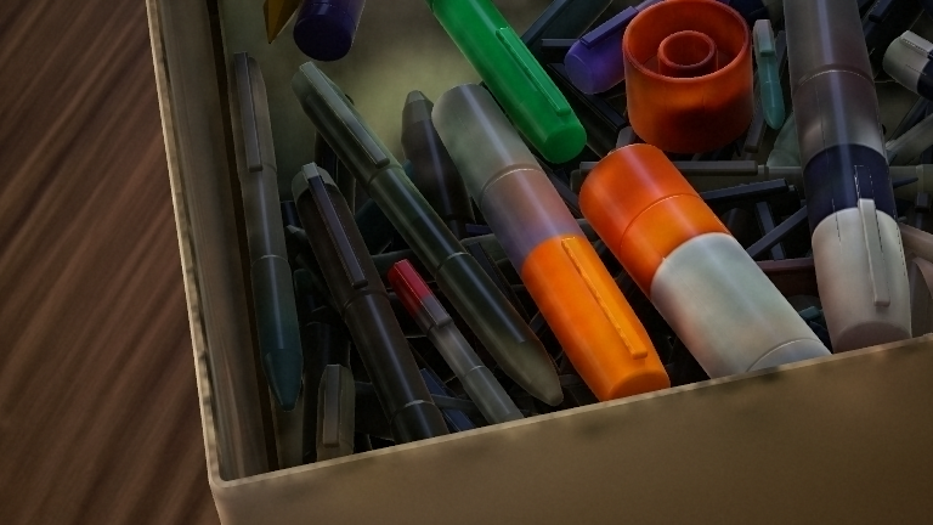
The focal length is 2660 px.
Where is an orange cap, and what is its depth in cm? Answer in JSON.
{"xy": [666, 82], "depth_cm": 52.7}
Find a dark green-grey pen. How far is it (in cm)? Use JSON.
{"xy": [531, 353], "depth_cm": 49.7}
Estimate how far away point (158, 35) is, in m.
0.478
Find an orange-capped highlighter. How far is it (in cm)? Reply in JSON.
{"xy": [469, 141], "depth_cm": 53.2}
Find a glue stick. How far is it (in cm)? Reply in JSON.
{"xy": [688, 295], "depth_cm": 49.2}
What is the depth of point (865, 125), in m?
0.520
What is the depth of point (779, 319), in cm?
48.2
